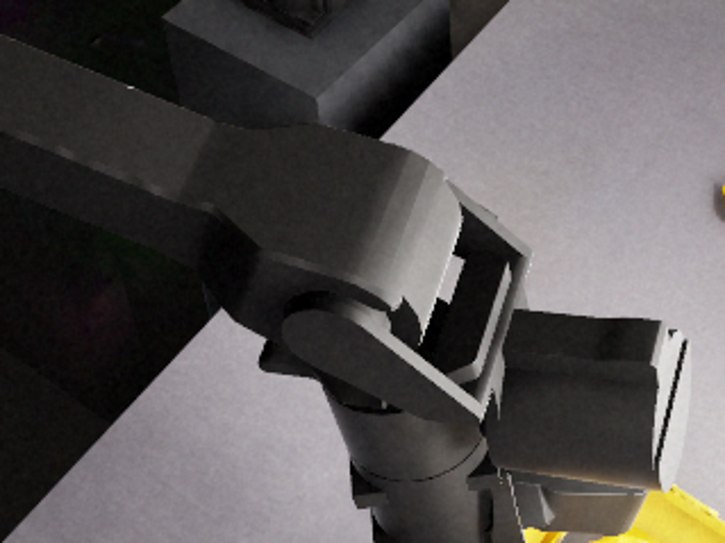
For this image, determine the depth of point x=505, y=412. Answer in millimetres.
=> Approx. 588 mm.
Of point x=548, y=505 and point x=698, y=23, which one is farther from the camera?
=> Point x=698, y=23.
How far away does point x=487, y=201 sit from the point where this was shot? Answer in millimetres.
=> Approx. 1019 mm.
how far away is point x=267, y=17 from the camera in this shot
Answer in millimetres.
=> Approx. 1141 mm.
